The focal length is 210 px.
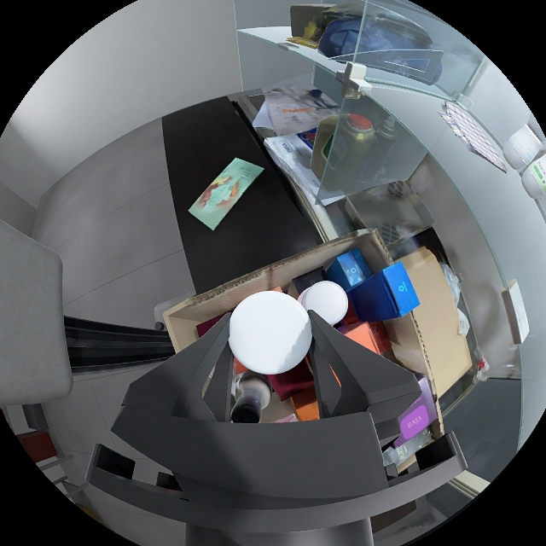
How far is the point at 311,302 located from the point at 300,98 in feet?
2.616

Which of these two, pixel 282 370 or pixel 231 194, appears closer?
pixel 282 370

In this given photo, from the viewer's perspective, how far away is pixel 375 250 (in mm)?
225

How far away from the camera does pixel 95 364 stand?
0.255 m

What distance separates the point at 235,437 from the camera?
0.038 m

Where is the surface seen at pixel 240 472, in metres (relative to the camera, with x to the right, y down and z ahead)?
(-0.007, 0.044, 0.031)

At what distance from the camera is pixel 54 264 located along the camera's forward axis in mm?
142

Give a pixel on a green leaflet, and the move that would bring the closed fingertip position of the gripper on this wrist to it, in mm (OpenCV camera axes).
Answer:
[221, 202], offset (-115, -186, 324)

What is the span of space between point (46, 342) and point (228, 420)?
0.190 m

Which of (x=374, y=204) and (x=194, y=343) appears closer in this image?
(x=194, y=343)

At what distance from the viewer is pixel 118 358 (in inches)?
12.77

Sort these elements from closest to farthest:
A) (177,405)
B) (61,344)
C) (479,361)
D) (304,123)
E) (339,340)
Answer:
(177,405), (339,340), (61,344), (479,361), (304,123)

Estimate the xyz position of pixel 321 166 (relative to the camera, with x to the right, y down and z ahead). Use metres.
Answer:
(0.106, -0.234, 0.414)

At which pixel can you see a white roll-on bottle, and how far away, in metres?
(265, 333), 0.107 metres

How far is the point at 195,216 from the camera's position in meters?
0.437

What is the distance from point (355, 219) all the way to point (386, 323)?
0.266 metres

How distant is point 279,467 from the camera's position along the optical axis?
0.104 feet

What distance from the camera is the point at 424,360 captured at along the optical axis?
18.7 centimetres

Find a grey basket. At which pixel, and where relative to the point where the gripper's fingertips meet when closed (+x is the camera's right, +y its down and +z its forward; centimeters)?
[393, 212], offset (31.0, -18.3, 33.9)

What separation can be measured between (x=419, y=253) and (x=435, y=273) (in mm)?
66
